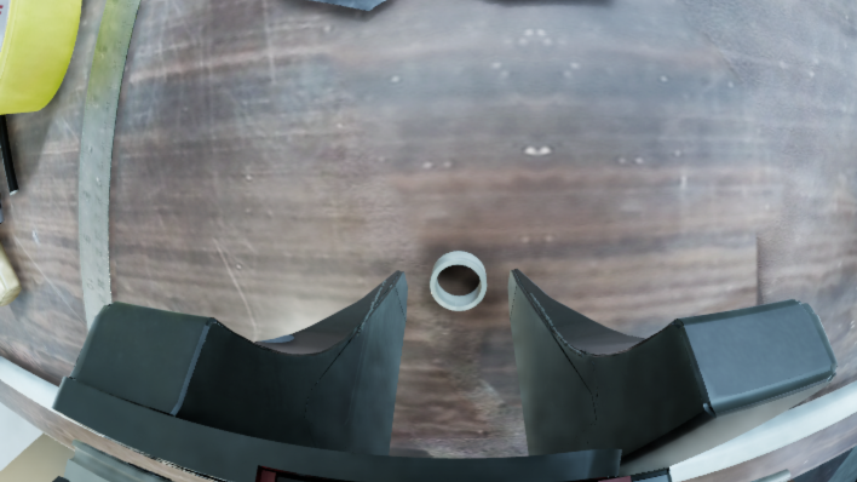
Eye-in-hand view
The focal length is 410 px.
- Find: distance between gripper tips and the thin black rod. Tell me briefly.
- About 0.298 meters.
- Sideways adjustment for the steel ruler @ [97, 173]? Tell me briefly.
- Roughly 0.184 meters left for the steel ruler.
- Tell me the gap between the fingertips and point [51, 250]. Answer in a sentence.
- The fingertips are 0.256 meters from point [51, 250].
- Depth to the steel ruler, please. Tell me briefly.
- Roughly 0.150 meters.
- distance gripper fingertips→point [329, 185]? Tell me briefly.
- Approximately 0.057 meters.
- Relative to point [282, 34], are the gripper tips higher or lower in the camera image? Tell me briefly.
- In the camera image, the gripper tips appear lower than point [282, 34].
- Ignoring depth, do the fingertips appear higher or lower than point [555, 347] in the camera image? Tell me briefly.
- The fingertips are higher in the camera image.
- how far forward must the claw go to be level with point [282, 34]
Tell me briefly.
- 0.060 meters or so.
